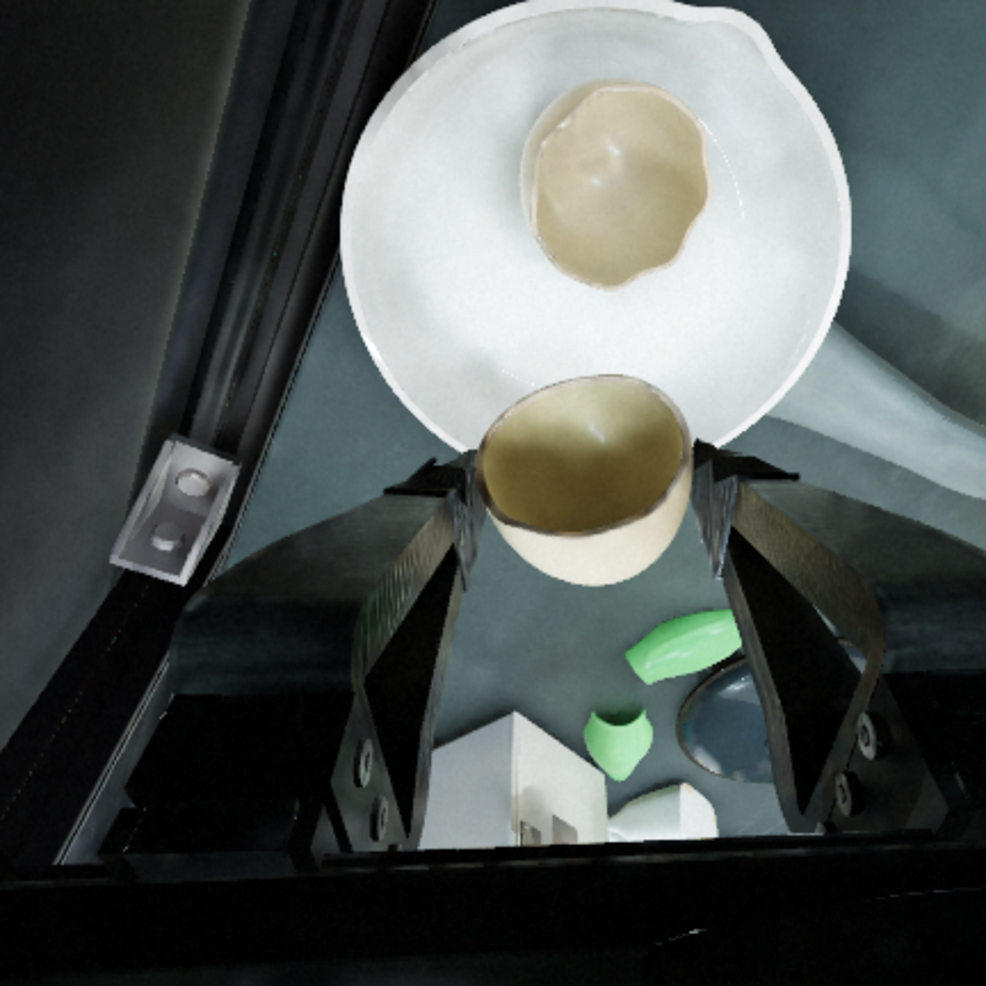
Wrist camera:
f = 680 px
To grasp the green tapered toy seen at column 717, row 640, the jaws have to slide right.
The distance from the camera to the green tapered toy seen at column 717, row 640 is 27.8 cm.
